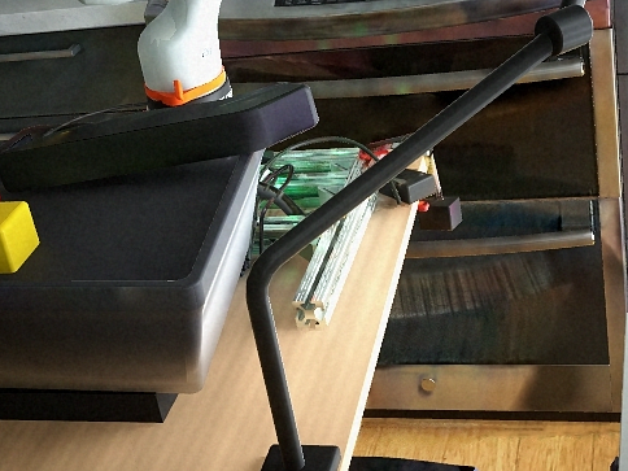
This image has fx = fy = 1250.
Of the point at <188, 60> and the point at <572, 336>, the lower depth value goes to the point at <188, 60>.
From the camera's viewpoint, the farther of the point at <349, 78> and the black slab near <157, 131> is the point at <349, 78>.
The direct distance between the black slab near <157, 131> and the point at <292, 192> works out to 0.3 metres.
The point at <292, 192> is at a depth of 1.8 metres.
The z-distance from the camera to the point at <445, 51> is 2.0 metres.
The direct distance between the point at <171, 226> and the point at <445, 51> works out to 0.8 metres.
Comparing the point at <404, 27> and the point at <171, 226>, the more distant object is the point at <404, 27>.
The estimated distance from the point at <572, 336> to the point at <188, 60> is 1.0 metres.
